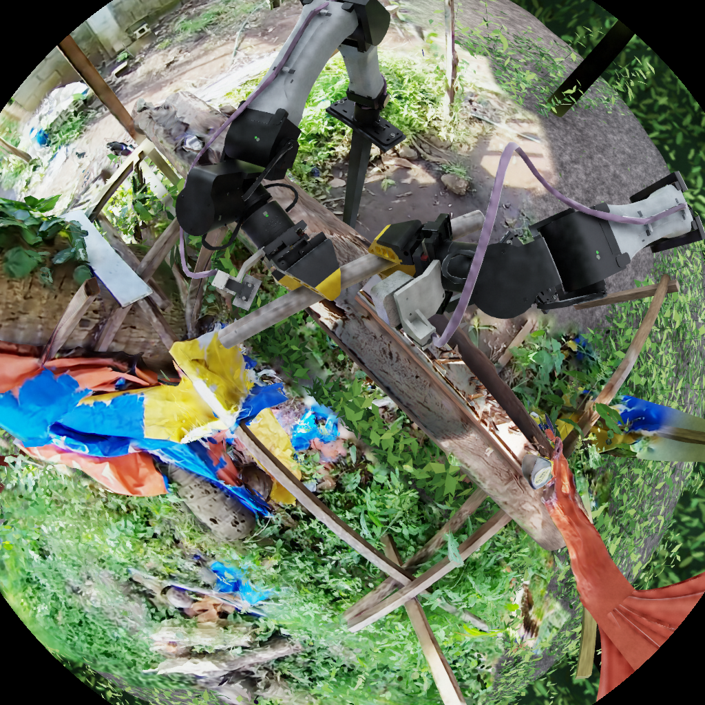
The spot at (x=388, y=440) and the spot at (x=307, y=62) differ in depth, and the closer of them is the spot at (x=307, y=62).
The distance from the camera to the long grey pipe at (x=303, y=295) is 343 mm.
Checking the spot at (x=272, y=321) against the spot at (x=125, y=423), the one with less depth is the spot at (x=272, y=321).
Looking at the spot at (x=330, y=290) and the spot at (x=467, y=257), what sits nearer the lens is the spot at (x=467, y=257).
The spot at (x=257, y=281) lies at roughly 342 mm from the camera.
